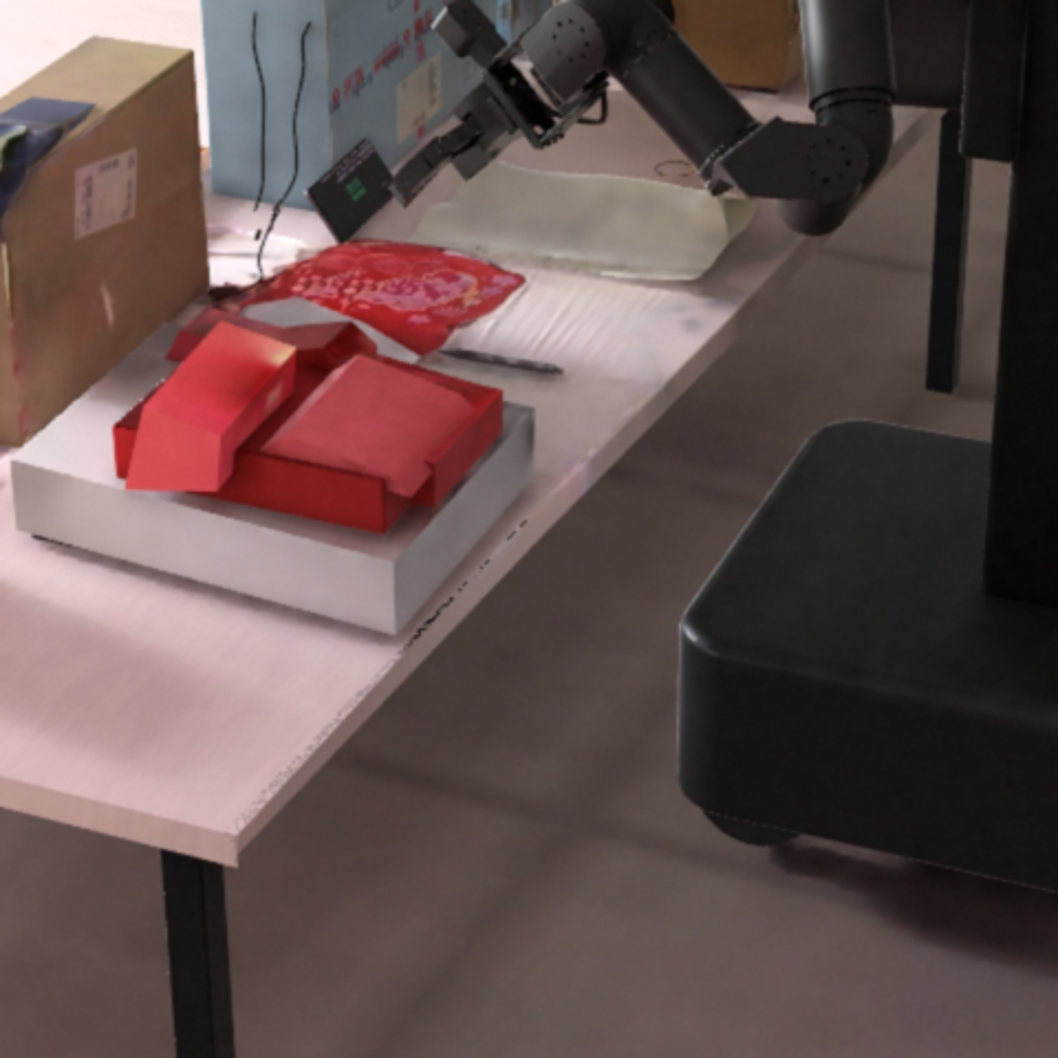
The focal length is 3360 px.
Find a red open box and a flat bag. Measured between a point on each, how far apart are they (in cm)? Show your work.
Red open box: pixel (404, 435), depth: about 297.8 cm
Flat bag: pixel (635, 247), depth: about 363.2 cm
Difference in the image plane: about 34.1 cm
Depth difference = 363.2 - 297.8 = 65.4 cm
Distance = sqrt(difference in the image plane^2 + depth difference^2) = sqrt(34.1^2 + 65.4^2) = 73.8 cm
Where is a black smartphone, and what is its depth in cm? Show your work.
Location: (344, 203)
Edge pixels: (332, 167), (374, 215)
Apparent size = sqrt((374 - 332)^2 + (215 - 167)^2) = 64 px
Physical size: about 7.2 cm
Depth = focal length * physical size / apparent size = 3360 * 7.2 / 64 = 378.0 cm
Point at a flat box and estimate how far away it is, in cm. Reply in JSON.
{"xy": [62, 481], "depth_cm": 307.5}
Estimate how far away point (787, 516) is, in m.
3.965
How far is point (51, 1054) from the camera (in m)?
3.652
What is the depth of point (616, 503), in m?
4.660
